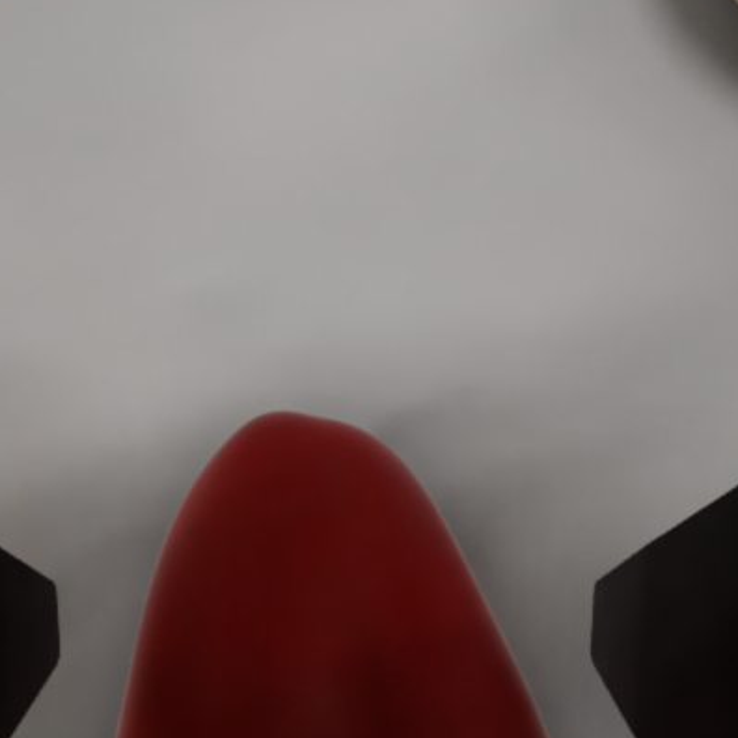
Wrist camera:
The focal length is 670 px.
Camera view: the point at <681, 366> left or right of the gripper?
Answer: Right.
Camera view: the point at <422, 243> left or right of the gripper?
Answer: Right.
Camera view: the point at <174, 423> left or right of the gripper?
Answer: Left.
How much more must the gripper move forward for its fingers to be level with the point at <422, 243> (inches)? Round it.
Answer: 4 in.
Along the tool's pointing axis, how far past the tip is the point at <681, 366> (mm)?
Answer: 60 mm.
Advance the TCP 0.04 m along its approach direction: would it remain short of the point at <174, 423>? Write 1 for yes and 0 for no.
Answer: 1
